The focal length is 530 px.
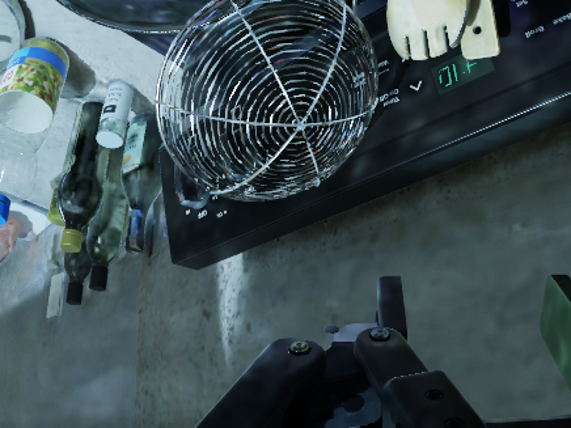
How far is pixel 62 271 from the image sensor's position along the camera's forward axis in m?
1.099

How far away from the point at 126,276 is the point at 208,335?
0.275m

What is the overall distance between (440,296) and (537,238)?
0.333 ft

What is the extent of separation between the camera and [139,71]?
77.4cm

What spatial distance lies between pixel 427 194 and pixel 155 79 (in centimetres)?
49.2

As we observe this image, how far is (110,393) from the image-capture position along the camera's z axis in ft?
2.611

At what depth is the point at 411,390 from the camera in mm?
91

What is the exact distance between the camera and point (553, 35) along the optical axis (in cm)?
32.3

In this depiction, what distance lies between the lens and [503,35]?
0.349m

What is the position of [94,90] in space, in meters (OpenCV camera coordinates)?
(-0.315, -0.200, 0.811)

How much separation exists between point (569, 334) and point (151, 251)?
30.08 inches

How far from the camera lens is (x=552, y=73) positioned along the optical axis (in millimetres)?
321

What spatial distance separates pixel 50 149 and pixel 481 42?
870mm

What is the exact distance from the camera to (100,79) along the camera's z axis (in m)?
0.786

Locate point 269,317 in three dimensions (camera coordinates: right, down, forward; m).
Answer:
(-0.020, 0.118, 0.595)

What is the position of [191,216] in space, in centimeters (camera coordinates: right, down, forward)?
(-10.2, 0.3, 56.5)

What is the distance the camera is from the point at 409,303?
1.546ft
